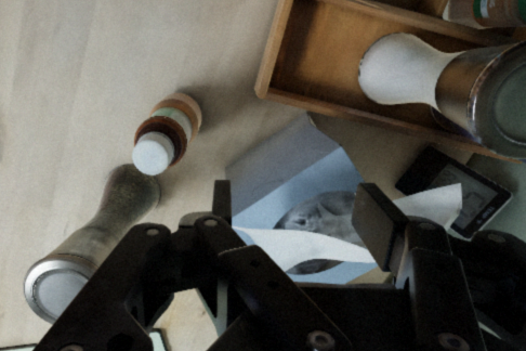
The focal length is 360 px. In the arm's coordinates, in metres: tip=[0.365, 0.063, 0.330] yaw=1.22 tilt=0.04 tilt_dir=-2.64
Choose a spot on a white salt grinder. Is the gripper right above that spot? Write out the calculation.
White salt grinder: pixel (388, 81)
Spot straight below the gripper: (256, 104)
Error right in the image ≈ 0.113 m
Error up in the image ≈ 0.033 m
Image right, in the arm's axes = (cos(yaw), sin(yaw)) = (cos(1.22), sin(1.22)) = (0.344, 0.939)
Image up, in the arm's axes = (-sin(yaw), cos(yaw)) = (-0.939, 0.344)
Move = error right * image right + error up * image up = 0.113 * (0.344, 0.939) + 0.033 * (-0.939, 0.344) = (0.008, 0.117) m
Goal = tip + move = (0.365, 0.063) + (0.008, 0.117) = (0.373, 0.180) m
Length of the move = sqrt(0.008^2 + 0.117^2) = 0.117 m
Lined up (within 0.02 m)? 0.117 >= 0.02, so no
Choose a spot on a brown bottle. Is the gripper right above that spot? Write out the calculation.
Brown bottle: pixel (186, 118)
Spot straight below the gripper: (256, 104)
Error right in the image ≈ -0.068 m
Error up in the image ≈ -0.004 m
Image right, in the arm's axes = (cos(yaw), sin(yaw)) = (cos(1.22), sin(1.22)) = (0.344, 0.939)
Image up, in the arm's axes = (-sin(yaw), cos(yaw)) = (-0.939, 0.344)
Move = error right * image right + error up * image up = -0.068 * (0.344, 0.939) + (-0.004) * (-0.939, 0.344) = (-0.020, -0.065) m
Goal = tip + move = (0.365, 0.063) + (-0.020, -0.065) = (0.345, -0.002) m
Length of the move = sqrt((-0.020)^2 + (-0.065)^2) = 0.068 m
Lined up (within 0.02 m)? 0.068 >= 0.02, so no
